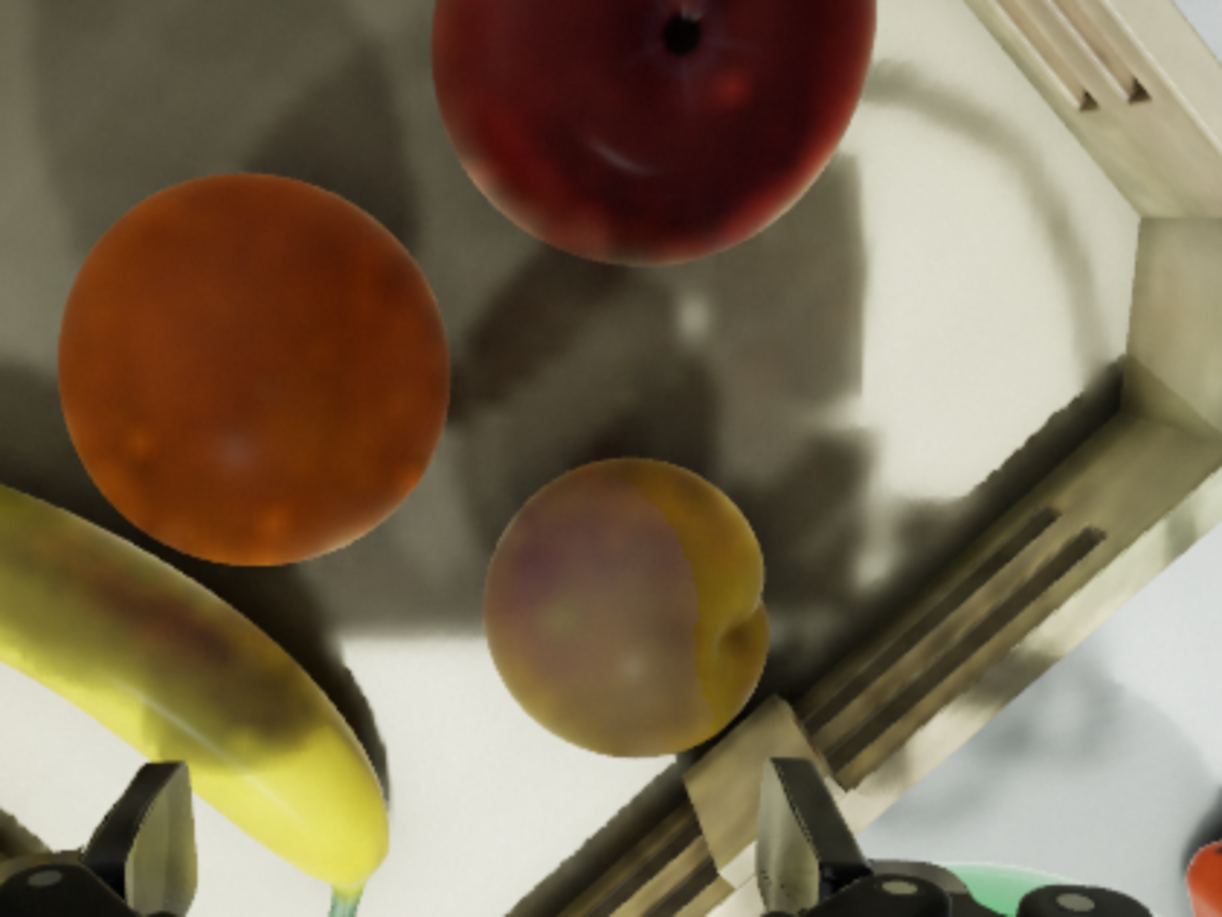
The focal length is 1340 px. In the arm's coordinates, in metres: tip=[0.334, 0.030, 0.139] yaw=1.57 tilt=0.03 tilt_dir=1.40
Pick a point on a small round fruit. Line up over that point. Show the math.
Small round fruit: at (651, 552)
Spot straight below the gripper: (476, 616)
Gap right in the picture: about 0.033 m
Gap up in the picture: about 0.027 m
Picture right, in the arm's axes = (cos(yaw), sin(yaw)) = (cos(1.57), sin(1.57)) = (0.001, 1.000)
Picture up, in the arm's axes = (-sin(yaw), cos(yaw)) = (-1.000, 0.001)
Move = gap right * picture right + gap up * picture up = 0.033 * (0.001, 1.000) + 0.027 * (-1.000, 0.001) = (-0.027, 0.033) m
New position = tip + move = (0.334, 0.030) + (-0.027, 0.033) = (0.307, 0.063) m
Distance to move = sqrt((-0.027)^2 + 0.033^2) = 0.043 m
Lined up already (within 0.02 m)? 0.043 >= 0.02, so no
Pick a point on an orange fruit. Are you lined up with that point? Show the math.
Orange fruit: at (329, 390)
Spot straight below the gripper: (476, 616)
Gap right in the picture: about -0.025 m
Gap up in the picture: about 0.060 m
Picture right, in the arm's axes = (cos(yaw), sin(yaw)) = (cos(1.57), sin(1.57)) = (0.001, 1.000)
Picture up, in the arm's axes = (-sin(yaw), cos(yaw)) = (-1.000, 0.001)
Move = gap right * picture right + gap up * picture up = -0.025 * (0.001, 1.000) + 0.060 * (-1.000, 0.001) = (-0.060, -0.025) m
New position = tip + move = (0.334, 0.030) + (-0.060, -0.025) = (0.274, 0.005) m
Distance to move = sqrt((-0.060)^2 + (-0.025)^2) = 0.065 m
Lined up (within 0.02 m)? 0.065 >= 0.02, so no
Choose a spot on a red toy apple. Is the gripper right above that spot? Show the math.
Red toy apple: at (573, 18)
Spot straight below the gripper: (476, 616)
Gap right in the picture: about 0.015 m
Gap up in the picture: about 0.116 m
Picture right, in the arm's axes = (cos(yaw), sin(yaw)) = (cos(1.57), sin(1.57)) = (0.001, 1.000)
Picture up, in the arm's axes = (-sin(yaw), cos(yaw)) = (-1.000, 0.001)
Move = gap right * picture right + gap up * picture up = 0.015 * (0.001, 1.000) + 0.116 * (-1.000, 0.001) = (-0.116, 0.015) m
New position = tip + move = (0.334, 0.030) + (-0.116, 0.015) = (0.218, 0.045) m
Distance to move = sqrt((-0.116)^2 + 0.015^2) = 0.117 m
Lined up (within 0.02 m)? 0.117 >= 0.02, so no
